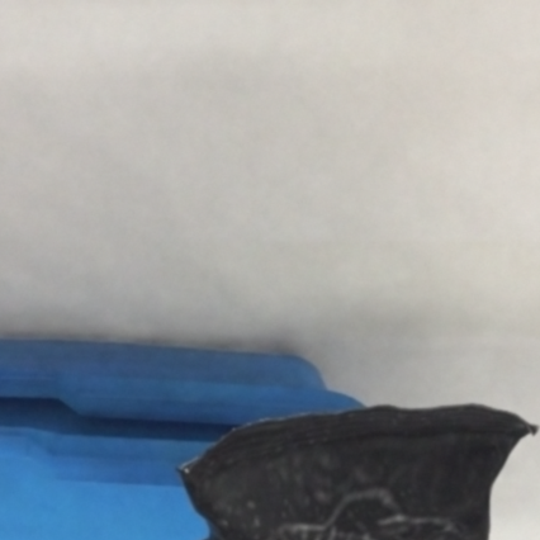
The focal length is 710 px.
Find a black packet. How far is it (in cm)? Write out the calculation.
Location: (294, 531)
Edges: (191, 505), (490, 505)
Size in the image = 490 - 191 = 299 px
Real size ~ 6.8 cm
Depth = focal length * real size / size in the image = 710 * 6.8 / 299 = 16.1 cm
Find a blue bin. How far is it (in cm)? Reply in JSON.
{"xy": [42, 373], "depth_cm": 27.0}
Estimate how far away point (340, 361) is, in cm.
34.7
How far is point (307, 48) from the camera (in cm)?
27.8
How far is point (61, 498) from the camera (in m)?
0.338
